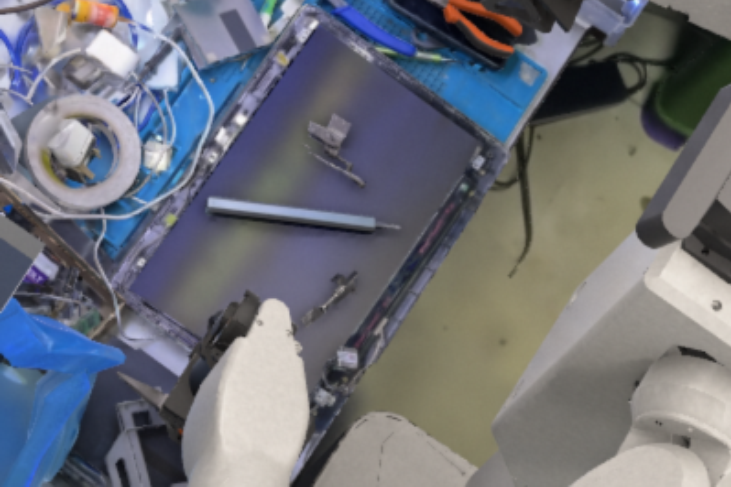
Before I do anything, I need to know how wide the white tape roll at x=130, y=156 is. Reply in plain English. Close to 12 cm.
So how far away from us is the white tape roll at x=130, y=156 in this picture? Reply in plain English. Somewhere near 432 cm.
